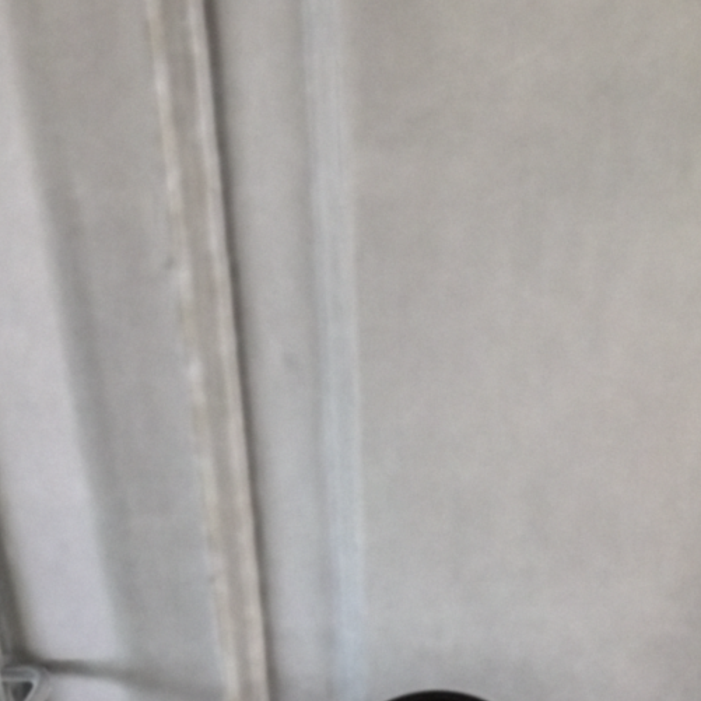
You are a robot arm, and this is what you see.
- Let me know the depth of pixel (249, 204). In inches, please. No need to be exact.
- About 9 in from the camera.
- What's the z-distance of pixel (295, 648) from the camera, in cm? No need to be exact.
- Its depth is about 27 cm.
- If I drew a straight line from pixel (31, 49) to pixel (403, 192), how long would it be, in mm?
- approx 94 mm
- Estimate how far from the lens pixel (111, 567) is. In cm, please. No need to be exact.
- About 25 cm.
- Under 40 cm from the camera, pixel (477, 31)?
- yes
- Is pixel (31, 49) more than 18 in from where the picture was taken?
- no
